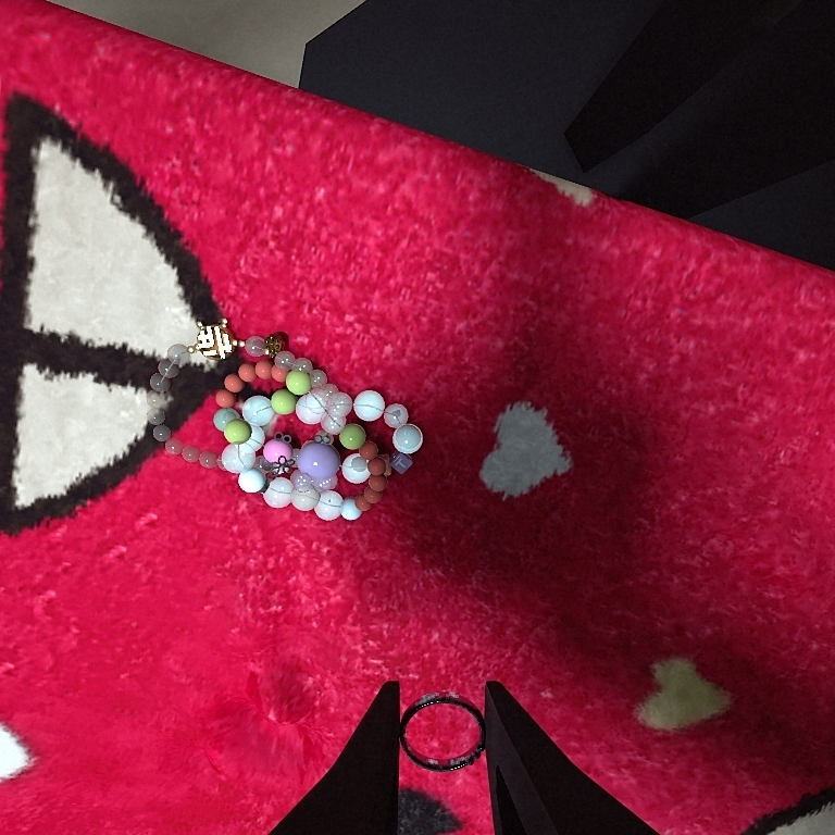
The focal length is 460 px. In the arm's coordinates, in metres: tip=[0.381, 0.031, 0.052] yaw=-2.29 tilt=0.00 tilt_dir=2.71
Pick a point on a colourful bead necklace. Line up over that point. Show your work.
Colourful bead necklace: pixel (260, 409)
Going straight down, the gripper lands at: (432, 561)
Gap right in the picture ≈ -0.054 m
Gap up in the picture ≈ 0.055 m
Picture right, in the arm's axes = (cos(yaw), sin(yaw)) = (cos(-2.29), sin(-2.29)) = (-0.659, -0.752)
Picture up, in the arm's axes = (-sin(yaw), cos(yaw)) = (0.752, -0.659)
Move = gap right · picture right + gap up · picture up = -0.054 · (-0.659, -0.752) + 0.055 · (0.752, -0.659) = (0.077, 0.004) m
Target = tip + move = (0.381, 0.031) + (0.077, 0.004) = (0.458, 0.035) m
Distance to move = √(0.077² + 0.004²) = 0.077 m
Lined up already (within 0.02 m)? 0.077 ≥ 0.02, so no
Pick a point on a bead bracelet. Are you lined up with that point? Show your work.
Bead bracelet: pixel (214, 336)
Going straight down, the gripper lands at: (432, 561)
Gap right in the picture ≈ -0.068 m
Gap up in the picture ≈ 0.077 m
Picture right, in the arm's axes = (cos(yaw), sin(yaw)) = (cos(-2.29), sin(-2.29)) = (-0.659, -0.752)
Picture up, in the arm's axes = (-sin(yaw), cos(yaw)) = (0.752, -0.659)
Move = gap right · picture right + gap up · picture up = -0.068 · (-0.659, -0.752) + 0.077 · (0.752, -0.659) = (0.103, 0.000) m
Target = tip + move = (0.381, 0.031) + (0.103, 0.000) = (0.484, 0.031) m
Distance to move = √(0.103² + 0.000²) = 0.103 m
Lined up (within 0.02 m)? 0.103 ≥ 0.02, so no
